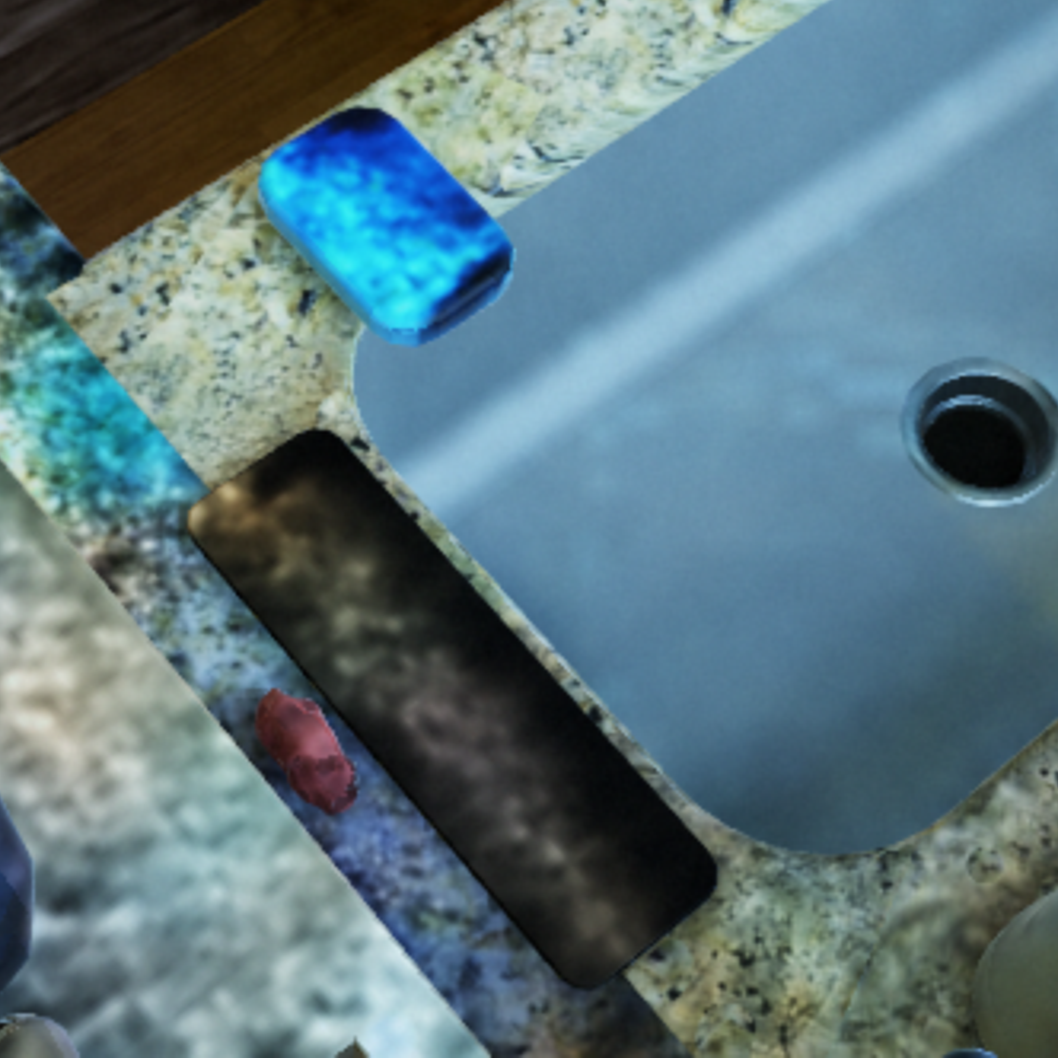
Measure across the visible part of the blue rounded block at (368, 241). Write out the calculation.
Actual size ≈ 8.7 cm
Opposite edges: (325, 283), (446, 168)
Apparent size = √((446 - 325)² + (283 - 168)²) = 167 px
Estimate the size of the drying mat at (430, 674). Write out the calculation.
Actual size ≈ 29.7 cm
Opposite edges: (251, 463), (657, 942)
Apparent size = √((657 - 251)² + (942 - 463)²) = 628 px
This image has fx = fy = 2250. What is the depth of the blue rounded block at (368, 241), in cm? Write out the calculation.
Depth = focal length × actual size / apparent size = 2250 × 8.7 / 167 = 117.2 cm
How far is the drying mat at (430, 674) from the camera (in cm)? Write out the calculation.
Depth = focal length × actual size / apparent size = 2250 × 29.7 / 628 = 106.4 cm
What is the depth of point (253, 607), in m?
1.040
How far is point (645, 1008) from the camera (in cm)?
97.3
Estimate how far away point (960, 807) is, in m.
1.029
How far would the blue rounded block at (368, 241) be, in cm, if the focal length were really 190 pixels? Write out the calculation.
Depth = focal length × actual size / apparent size = 190 × 8.7 / 167 = 9.9 cm
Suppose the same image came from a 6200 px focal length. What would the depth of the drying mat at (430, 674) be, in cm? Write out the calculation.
Depth = focal length × actual size / apparent size = 6200 × 29.7 / 628 = 293.2 cm
